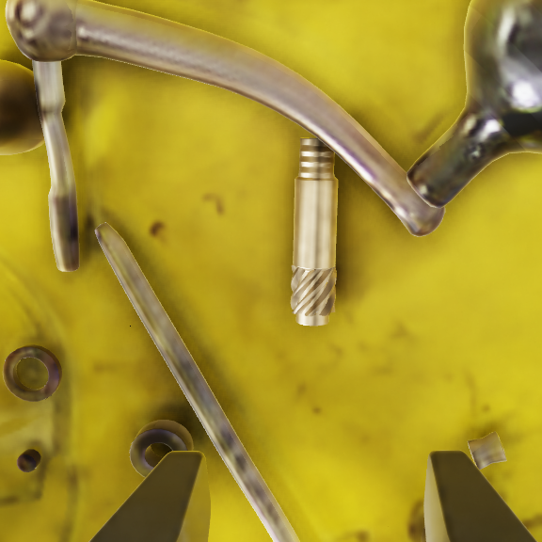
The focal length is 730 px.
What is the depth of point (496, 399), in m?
0.14
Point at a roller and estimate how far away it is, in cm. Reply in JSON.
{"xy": [490, 448], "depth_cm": 13.6}
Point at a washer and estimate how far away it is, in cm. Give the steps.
Location: (40, 351)
Edges: (5, 359), (59, 386)
Size in pixels = sqrt((59 - 5)^2 + (386 - 359)^2) = 60 px
Real size ≈ 1.1 cm
Distance from the camera = focal length * real size / size in pixels = 730 * 1.1 / 60 = 13.4 cm
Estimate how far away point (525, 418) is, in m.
0.14
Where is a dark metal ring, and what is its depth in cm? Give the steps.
Location: (147, 436)
Edges: (130, 460), (185, 428)
Size in pixels = sqrt((185 - 130)^2 + (460 - 428)^2) = 64 px
Real size ≈ 1.2 cm
Distance from the camera = focal length * real size / size in pixels = 730 * 1.2 / 64 = 13.7 cm
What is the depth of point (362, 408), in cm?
14.2
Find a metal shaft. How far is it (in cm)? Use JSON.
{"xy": [172, 343], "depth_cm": 13.3}
